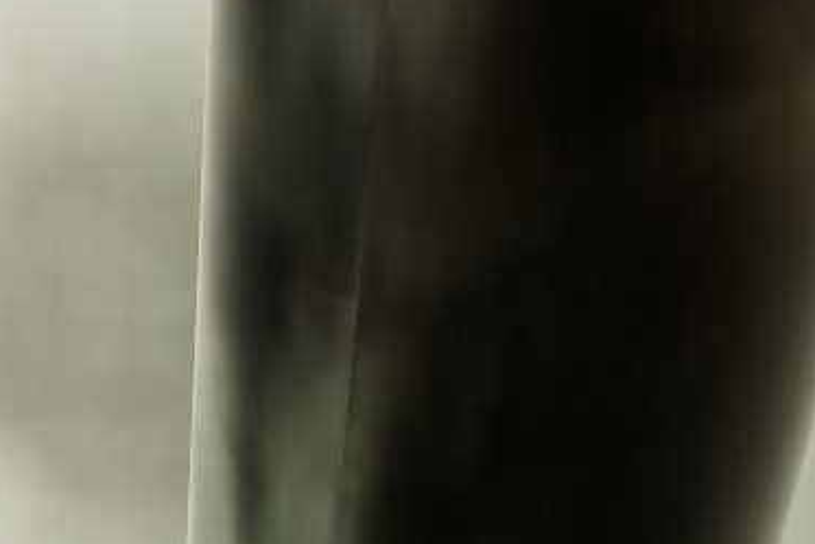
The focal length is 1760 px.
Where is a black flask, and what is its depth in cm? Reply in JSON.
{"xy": [431, 247], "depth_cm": 15.3}
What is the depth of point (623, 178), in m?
0.15
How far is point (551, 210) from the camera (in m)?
0.15
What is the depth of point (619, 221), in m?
0.15
